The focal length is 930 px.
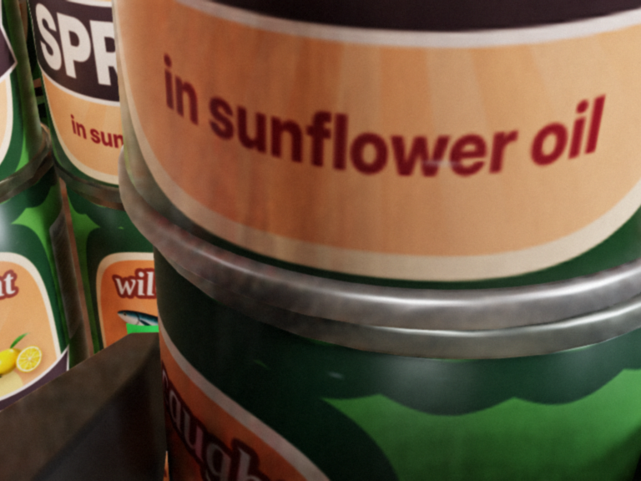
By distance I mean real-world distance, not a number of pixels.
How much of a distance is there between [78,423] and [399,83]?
0.041 meters

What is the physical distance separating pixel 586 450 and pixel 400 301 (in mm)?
24

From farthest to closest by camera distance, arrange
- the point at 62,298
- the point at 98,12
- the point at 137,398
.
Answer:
the point at 62,298, the point at 98,12, the point at 137,398

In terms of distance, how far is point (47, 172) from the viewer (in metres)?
0.198

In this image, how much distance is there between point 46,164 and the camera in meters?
0.195

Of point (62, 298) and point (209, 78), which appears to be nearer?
point (209, 78)

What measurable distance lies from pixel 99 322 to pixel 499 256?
156 mm

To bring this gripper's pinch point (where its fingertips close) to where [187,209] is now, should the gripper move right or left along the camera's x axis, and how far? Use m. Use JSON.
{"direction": "left", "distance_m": 0.017}

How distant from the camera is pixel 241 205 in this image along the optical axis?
0.066 m

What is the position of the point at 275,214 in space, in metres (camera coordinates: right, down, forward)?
(-0.003, -0.002, 0.065)

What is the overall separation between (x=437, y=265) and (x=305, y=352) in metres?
0.014

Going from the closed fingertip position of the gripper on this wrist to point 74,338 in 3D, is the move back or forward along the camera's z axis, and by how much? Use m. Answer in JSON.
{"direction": "forward", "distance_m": 0.108}

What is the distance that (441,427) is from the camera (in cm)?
7.2

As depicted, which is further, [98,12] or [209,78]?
[98,12]

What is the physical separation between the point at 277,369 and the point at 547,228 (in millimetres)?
24

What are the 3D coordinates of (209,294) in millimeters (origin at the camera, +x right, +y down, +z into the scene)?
(-9, 4, 74)

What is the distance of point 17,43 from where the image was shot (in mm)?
178

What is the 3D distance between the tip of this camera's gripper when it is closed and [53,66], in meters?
0.097

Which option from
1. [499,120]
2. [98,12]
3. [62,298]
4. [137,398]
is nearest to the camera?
[499,120]

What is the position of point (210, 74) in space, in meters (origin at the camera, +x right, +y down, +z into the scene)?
(-0.007, -0.011, 0.062)

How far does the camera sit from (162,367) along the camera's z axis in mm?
92

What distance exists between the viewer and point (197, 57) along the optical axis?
63 mm

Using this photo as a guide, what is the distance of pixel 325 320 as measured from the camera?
0.223 ft

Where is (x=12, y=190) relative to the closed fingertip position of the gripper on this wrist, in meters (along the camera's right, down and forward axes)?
(-0.069, -0.025, 0.075)

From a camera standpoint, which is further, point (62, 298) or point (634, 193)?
point (62, 298)

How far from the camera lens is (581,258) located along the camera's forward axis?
66mm
